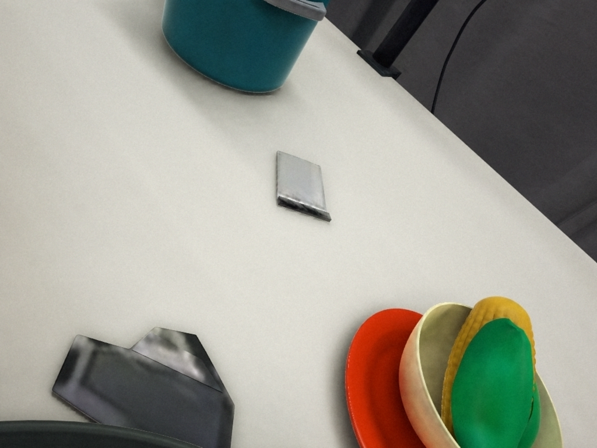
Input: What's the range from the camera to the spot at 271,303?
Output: 18.8 cm.
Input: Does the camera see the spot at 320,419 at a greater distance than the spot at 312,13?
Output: No.
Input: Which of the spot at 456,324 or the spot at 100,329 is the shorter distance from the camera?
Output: The spot at 100,329.
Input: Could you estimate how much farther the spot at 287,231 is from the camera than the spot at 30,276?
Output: 7.9 cm.
